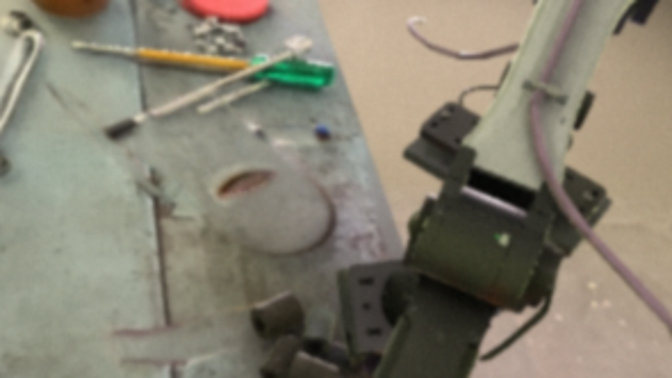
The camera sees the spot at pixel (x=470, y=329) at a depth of 598 mm.
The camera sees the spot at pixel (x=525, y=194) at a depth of 575 mm.
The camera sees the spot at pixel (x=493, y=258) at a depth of 557 mm.
